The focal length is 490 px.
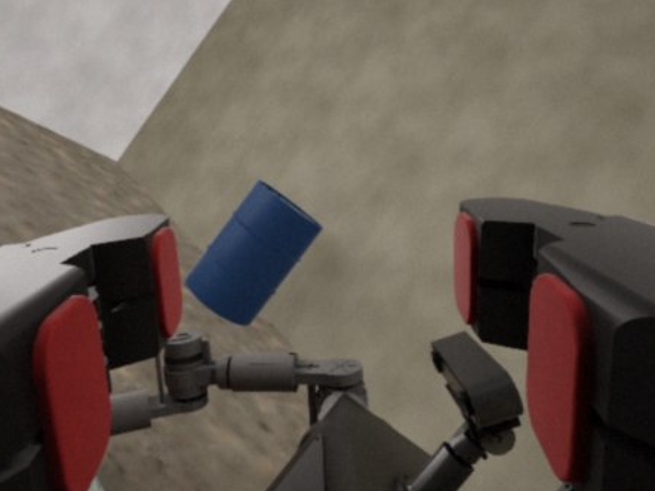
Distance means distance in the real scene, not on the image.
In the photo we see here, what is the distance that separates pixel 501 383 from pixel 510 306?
33.1cm

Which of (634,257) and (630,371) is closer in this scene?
(630,371)

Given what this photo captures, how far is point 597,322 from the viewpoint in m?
0.08

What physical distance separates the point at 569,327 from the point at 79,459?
0.09m

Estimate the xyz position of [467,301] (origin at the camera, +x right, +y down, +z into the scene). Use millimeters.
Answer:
(44, 18, 154)

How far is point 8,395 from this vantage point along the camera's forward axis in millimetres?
70

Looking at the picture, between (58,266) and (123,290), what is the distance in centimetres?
3.7

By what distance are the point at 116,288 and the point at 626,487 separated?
12.6cm

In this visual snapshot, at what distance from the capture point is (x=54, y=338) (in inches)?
3.14

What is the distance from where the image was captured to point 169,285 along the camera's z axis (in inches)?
6.24

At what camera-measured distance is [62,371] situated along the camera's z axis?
82 mm

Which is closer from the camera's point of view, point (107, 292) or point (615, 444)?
point (615, 444)

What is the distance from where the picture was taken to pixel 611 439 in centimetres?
7.5

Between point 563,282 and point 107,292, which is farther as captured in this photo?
point 107,292

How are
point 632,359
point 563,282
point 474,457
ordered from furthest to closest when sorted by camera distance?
point 474,457, point 563,282, point 632,359

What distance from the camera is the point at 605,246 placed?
0.10 metres

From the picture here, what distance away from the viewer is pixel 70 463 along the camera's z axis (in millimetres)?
83

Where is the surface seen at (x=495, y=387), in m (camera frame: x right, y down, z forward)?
(0.149, 0.126, 0.440)

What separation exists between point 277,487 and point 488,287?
596 millimetres

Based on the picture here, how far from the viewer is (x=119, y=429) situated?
2.969ft

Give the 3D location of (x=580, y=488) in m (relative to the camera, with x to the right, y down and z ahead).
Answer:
(0.043, 0.041, 0.085)

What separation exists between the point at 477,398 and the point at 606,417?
39.1cm

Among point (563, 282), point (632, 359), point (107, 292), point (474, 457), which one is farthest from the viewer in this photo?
point (474, 457)
